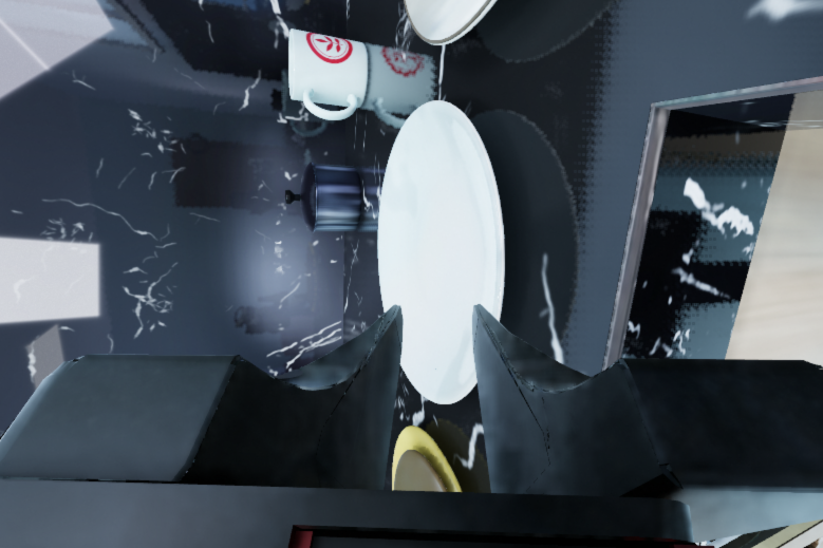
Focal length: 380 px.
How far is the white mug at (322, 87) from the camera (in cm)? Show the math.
Physical size ≈ 10.9 cm
Edges: (317, 116), (332, 37)
Size in pixels = sqrt((332 - 317)^2 + (116 - 37)^2) = 80 px
Distance = focal length * physical size / size in pixels = 380 * 10.9 / 80 = 51.8 cm
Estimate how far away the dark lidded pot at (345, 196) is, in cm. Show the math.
Physical size ≈ 10.3 cm
Edges: (336, 164), (337, 231)
Size in pixels = sqrt((337 - 336)^2 + (231 - 164)^2) = 67 px
Distance = focal length * physical size / size in pixels = 380 * 10.3 / 67 = 58.4 cm
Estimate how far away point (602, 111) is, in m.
0.172
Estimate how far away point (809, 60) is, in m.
0.107
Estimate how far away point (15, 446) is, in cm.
3.2
